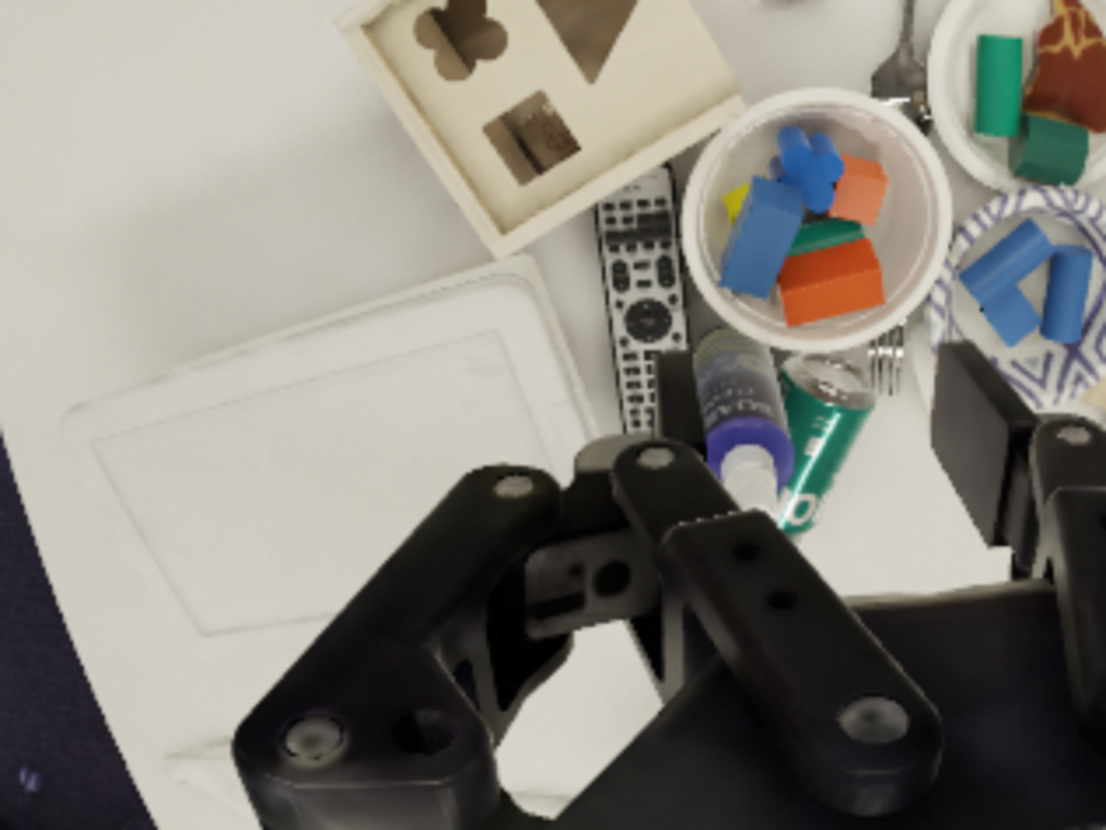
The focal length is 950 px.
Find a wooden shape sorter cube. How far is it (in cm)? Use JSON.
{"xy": [631, 71], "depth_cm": 42.8}
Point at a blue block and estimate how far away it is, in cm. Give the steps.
Pixel: (768, 197)
Opposite edges: (739, 293), (783, 183)
Span in pixels = sqrt((783 - 739)**2 + (293 - 183)**2) = 118 px
True span ~ 6.7 cm
Distance = focal length * true span / span in pixels = 950 * 6.7 / 118 = 53.9 cm
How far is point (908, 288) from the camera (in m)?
0.543
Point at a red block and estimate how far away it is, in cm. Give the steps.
Pixel: (848, 278)
Opposite edges: (777, 295), (881, 269)
Span in pixels = sqrt((881 - 777)**2 + (295 - 269)**2) = 107 px
True span ~ 6.1 cm
Distance = focal length * true span / span in pixels = 950 * 6.1 / 107 = 54.2 cm
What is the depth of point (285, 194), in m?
0.585
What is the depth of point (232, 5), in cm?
54.0
